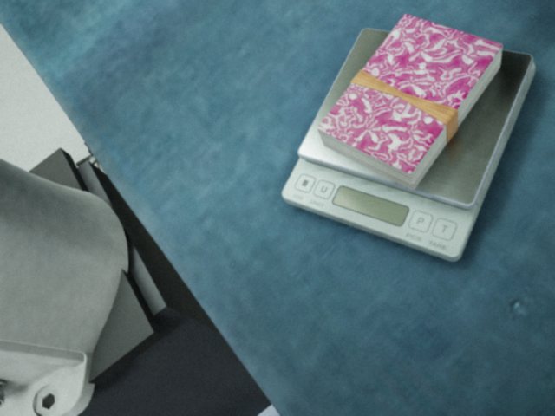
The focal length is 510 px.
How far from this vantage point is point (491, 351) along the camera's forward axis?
237mm

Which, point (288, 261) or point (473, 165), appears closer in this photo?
point (473, 165)

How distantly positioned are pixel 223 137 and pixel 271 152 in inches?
1.55

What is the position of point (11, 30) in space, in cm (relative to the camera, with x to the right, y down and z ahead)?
(-24.9, -16.6, 47.4)

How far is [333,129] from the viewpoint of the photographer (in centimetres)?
27.0

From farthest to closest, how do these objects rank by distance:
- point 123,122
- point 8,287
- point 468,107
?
1. point 123,122
2. point 468,107
3. point 8,287

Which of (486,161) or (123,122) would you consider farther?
(123,122)

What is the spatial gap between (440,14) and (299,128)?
119 millimetres

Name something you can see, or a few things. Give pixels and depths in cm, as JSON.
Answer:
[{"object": "digital scale", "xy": [480, 140], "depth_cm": 26.2}, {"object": "pink card pack", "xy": [380, 103], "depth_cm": 26.8}]

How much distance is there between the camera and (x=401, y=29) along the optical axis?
0.284 meters

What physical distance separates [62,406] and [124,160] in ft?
0.540

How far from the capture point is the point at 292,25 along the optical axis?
365 millimetres

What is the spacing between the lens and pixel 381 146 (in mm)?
257

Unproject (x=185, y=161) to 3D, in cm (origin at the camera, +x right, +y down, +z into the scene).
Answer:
(-6.3, -3.1, 34.3)

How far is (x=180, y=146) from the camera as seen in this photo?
13.77 inches

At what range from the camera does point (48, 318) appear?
264 mm

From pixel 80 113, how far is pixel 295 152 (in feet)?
0.612

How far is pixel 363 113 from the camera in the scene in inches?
10.57
